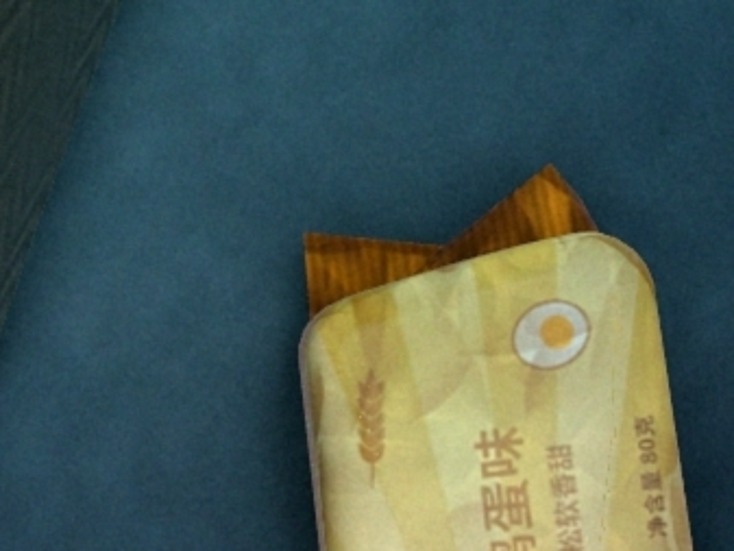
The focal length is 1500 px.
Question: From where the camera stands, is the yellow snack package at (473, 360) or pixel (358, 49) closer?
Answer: yellow snack package at (473, 360)

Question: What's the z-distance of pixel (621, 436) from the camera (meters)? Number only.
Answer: 0.237

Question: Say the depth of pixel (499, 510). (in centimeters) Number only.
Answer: 23.3

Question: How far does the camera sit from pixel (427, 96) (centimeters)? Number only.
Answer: 27.6

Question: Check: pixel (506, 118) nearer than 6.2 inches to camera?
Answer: No.

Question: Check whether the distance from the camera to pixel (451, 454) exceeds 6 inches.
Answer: Yes.

